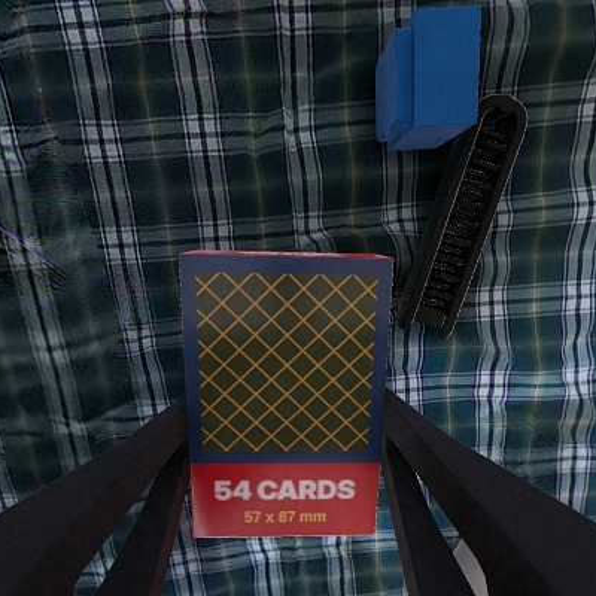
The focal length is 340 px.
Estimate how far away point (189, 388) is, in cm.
9.8
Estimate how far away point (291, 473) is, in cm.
10.4
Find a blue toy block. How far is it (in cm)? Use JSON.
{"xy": [413, 84], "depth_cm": 10.0}
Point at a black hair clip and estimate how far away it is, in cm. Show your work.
Pixel: (461, 270)
Edge pixels: (421, 323), (505, 93)
Span in the image = √((505 - 421)² + (323 - 93)²) = 245 px
Actual span ≈ 8.7 cm
Depth = focal length × actual span / span in the image = 340 × 8.7 / 245 = 12.1 cm
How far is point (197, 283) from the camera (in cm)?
9.2
